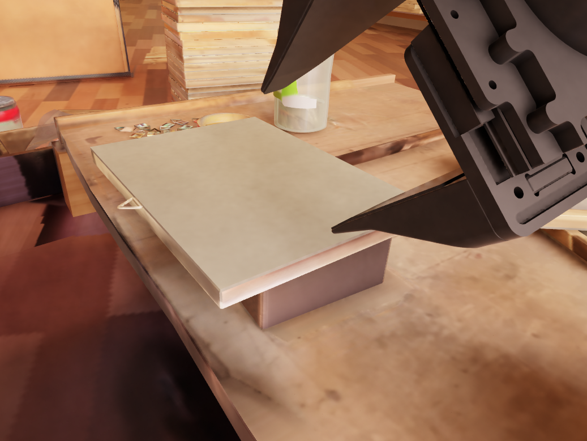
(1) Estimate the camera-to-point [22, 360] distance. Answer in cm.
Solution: 38 cm
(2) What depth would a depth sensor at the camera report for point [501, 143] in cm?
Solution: 12 cm
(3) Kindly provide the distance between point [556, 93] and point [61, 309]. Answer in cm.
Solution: 46 cm
